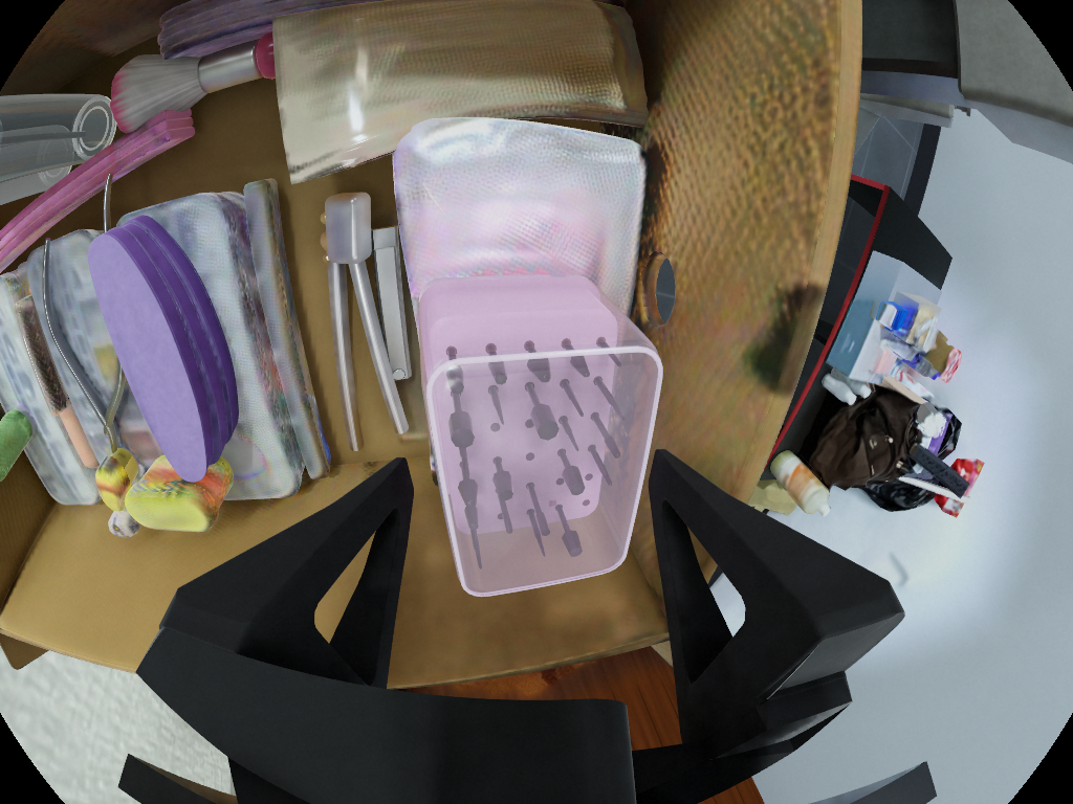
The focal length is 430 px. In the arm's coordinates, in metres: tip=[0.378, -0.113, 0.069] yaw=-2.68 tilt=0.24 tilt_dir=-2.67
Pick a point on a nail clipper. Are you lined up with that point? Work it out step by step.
Nail clipper: pixel (382, 269)
Spot straight below the gripper: (521, 447)
Gap right in the picture ~ -0.039 m
Gap up in the picture ~ 0.045 m
Picture right, in the arm's axes = (cos(yaw), sin(yaw)) = (cos(-2.68), sin(-2.68)) = (-0.895, -0.445)
Picture up, in the arm's axes = (-sin(yaw), cos(yaw)) = (0.445, -0.895)
Move = gap right * picture right + gap up * picture up = -0.039 * (-0.895, -0.445) + 0.045 * (0.445, -0.895) = (0.055, -0.023) m
Target = tip + move = (0.378, -0.113) + (0.055, -0.023) = (0.433, -0.136) m
Distance to move = sqrt(0.055**2 + (-0.023)**2) = 0.060 m
Lined up (within 0.02 m)? 0.060 >= 0.02, so no
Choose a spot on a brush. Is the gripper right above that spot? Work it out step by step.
Brush: pixel (181, 82)
Spot straight below the gripper: (521, 447)
Gap right in the picture ~ -0.104 m
Gap up in the picture ~ 0.129 m
Picture right, in the arm's axes = (cos(yaw), sin(yaw)) = (cos(-2.68), sin(-2.68)) = (-0.895, -0.445)
Picture up, in the arm's axes = (-sin(yaw), cos(yaw)) = (0.445, -0.895)
Move = gap right * picture right + gap up * picture up = -0.104 * (-0.895, -0.445) + 0.129 * (0.445, -0.895) = (0.150, -0.069) m
Target = tip + move = (0.378, -0.113) + (0.150, -0.069) = (0.528, -0.182) m
Distance to move = sqrt(0.150**2 + (-0.069)**2) = 0.165 m
Lined up (within 0.02 m)? 0.165 >= 0.02, so no
